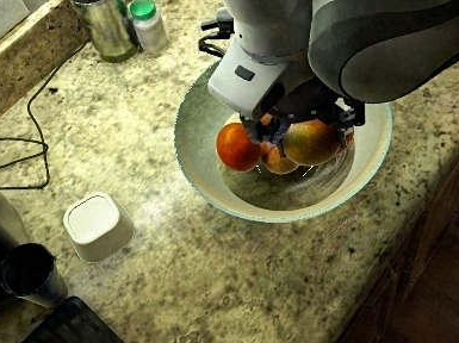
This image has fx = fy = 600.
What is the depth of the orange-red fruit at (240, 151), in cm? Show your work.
Real size ≈ 6.8 cm
Opposite edges: (221, 129), (253, 167)
Size in pixels = √((253 − 221)² + (167 − 129)²) = 50 px
Depth = focal length × real size ÷ size in pixels = 600 × 6.8 ÷ 50 = 81.6 cm
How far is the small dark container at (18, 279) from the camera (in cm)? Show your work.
Real size ≈ 8.7 cm
Opposite edges: (2, 261), (66, 283)
Size in pixels = √((66 − 2)² + (283 − 261)²) = 68 px
Depth = focal length × real size ÷ size in pixels = 600 × 8.7 ÷ 68 = 76.8 cm
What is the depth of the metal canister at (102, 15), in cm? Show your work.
Real size ≈ 7.5 cm
Opposite edges: (82, 23), (127, 7)
Size in pixels = √((127 − 82)² + (23 − 7)²) = 48 px
Depth = focal length × real size ÷ size in pixels = 600 × 7.5 ÷ 48 = 93.8 cm
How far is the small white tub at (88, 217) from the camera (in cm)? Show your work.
Real size ≈ 8.5 cm
Opposite edges: (71, 243), (125, 209)
Size in pixels = √((125 − 71)² + (243 − 209)²) = 64 px
Depth = focal length × real size ÷ size in pixels = 600 × 8.5 ÷ 64 = 79.7 cm
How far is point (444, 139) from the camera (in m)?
0.886
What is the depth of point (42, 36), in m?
0.977
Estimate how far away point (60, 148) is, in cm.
93.9
